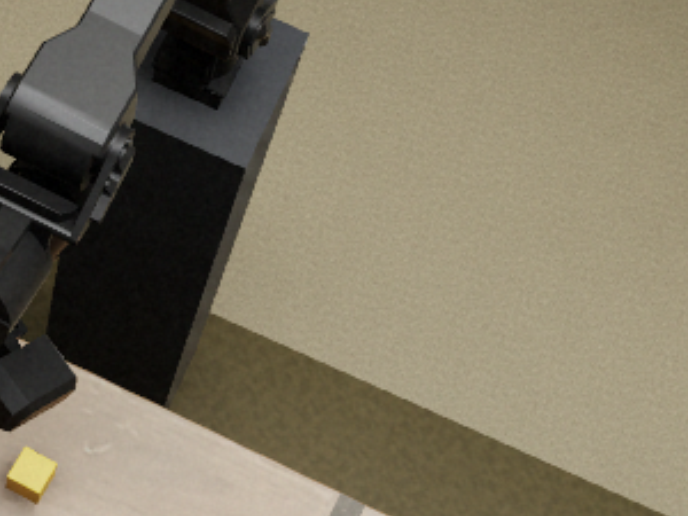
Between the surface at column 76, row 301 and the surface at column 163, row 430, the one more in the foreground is the surface at column 163, row 430.
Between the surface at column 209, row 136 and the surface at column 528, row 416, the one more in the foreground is the surface at column 209, row 136.
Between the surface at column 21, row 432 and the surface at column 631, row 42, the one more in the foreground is the surface at column 21, row 432.
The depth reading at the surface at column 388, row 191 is 2.5 m.
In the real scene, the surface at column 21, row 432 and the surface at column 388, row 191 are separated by 1.0 m, point to point.
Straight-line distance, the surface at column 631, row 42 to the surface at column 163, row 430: 1.3 m.
